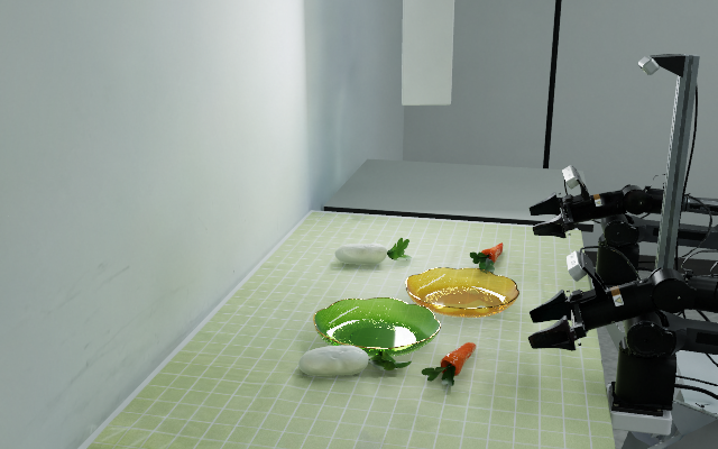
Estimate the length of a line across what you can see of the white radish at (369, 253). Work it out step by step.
Physical size: about 16.5 cm
Edge pixels: (336, 257), (403, 249)
Size in the image = sqrt((403 - 336)^2 + (257 - 249)^2) = 67 px
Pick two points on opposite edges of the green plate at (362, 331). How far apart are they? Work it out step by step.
Physical size: about 24.3 cm
Edge pixels: (316, 330), (440, 325)
Size in the image = sqrt((440 - 316)^2 + (330 - 325)^2) = 124 px
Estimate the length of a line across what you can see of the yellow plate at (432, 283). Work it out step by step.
Physical size: about 24.2 cm
Edge pixels: (407, 290), (519, 294)
Size in the image = sqrt((519 - 407)^2 + (294 - 290)^2) = 112 px
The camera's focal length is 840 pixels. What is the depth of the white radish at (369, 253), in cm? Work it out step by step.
Distance from the camera = focal length * physical size / size in the image = 840 * 16.5 / 67 = 206.9 cm
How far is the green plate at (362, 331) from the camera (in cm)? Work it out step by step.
Distance from the camera = focal length * physical size / size in the image = 840 * 24.3 / 124 = 164.6 cm
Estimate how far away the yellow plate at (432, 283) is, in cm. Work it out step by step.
Distance from the camera = focal length * physical size / size in the image = 840 * 24.2 / 112 = 181.5 cm
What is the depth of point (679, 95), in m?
1.560
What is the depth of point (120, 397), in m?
1.406
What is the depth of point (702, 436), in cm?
161.1
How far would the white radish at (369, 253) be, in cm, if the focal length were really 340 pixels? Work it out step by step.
Distance from the camera = focal length * physical size / size in the image = 340 * 16.5 / 67 = 83.7 cm
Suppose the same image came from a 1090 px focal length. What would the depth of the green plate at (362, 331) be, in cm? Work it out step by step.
Distance from the camera = focal length * physical size / size in the image = 1090 * 24.3 / 124 = 213.6 cm
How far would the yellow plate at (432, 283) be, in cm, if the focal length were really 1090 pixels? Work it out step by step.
Distance from the camera = focal length * physical size / size in the image = 1090 * 24.2 / 112 = 235.5 cm
